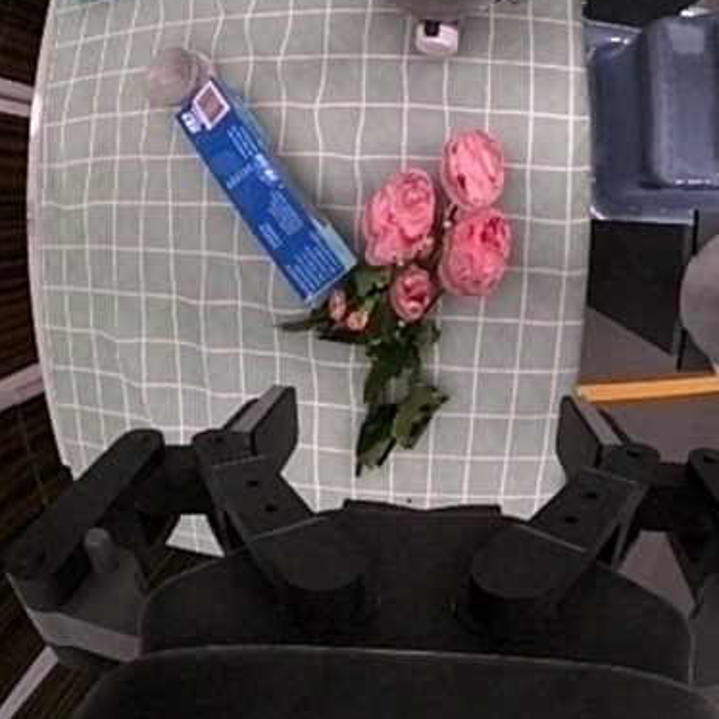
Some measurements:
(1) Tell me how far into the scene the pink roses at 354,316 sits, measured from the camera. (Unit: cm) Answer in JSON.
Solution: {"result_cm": 38}
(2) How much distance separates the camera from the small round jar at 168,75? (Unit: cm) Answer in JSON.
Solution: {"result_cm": 36}
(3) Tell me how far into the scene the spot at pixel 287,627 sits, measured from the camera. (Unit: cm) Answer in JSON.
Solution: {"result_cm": 6}
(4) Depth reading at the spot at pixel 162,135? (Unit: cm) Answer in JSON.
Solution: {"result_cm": 42}
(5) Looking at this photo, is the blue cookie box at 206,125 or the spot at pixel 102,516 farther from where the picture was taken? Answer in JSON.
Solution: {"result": "blue cookie box at 206,125"}
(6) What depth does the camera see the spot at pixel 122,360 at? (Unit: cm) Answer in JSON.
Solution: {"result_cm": 50}
